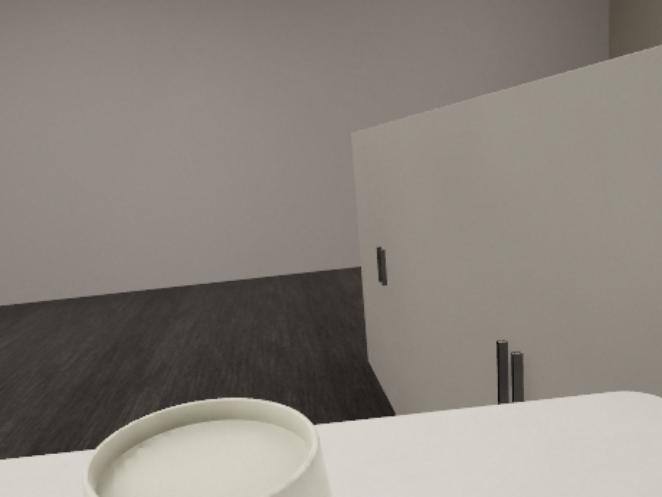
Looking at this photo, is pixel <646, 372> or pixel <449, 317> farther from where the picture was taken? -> The farther one is pixel <449, 317>.
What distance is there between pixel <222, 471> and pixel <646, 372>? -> Best guess: 658 millimeters.
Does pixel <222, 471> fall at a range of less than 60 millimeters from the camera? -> no
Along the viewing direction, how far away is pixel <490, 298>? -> Looks like 1100 millimeters.
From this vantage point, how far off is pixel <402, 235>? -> Looks like 1755 millimeters.
